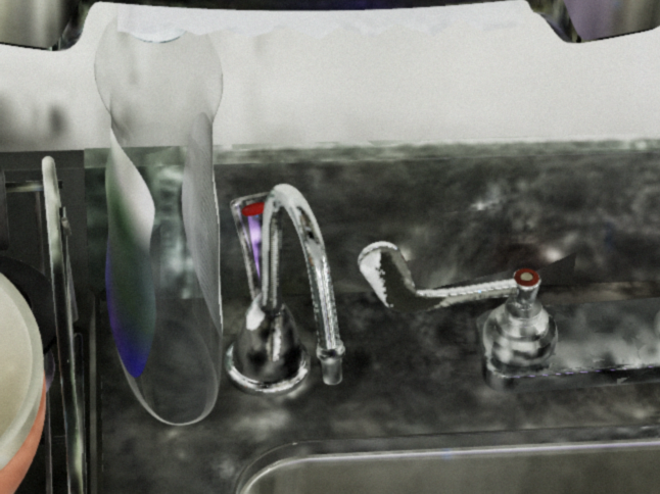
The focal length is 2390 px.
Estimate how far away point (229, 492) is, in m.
1.285
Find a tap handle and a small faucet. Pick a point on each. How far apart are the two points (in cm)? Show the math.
Tap handle: pixel (386, 268), depth ≈ 129.5 cm
Small faucet: pixel (281, 358), depth ≈ 133.3 cm
Offset across the image ≈ 8.1 cm
Depth offset = 133.3 − 129.5 = 3.8 cm
Straight-line distance = √(offset across the image² + depth offset²) = √(8.1² + 3.8²) = 8.9 cm
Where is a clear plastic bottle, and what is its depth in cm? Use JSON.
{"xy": [169, 136], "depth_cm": 120.4}
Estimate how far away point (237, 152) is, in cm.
134.3
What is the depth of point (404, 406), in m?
1.344
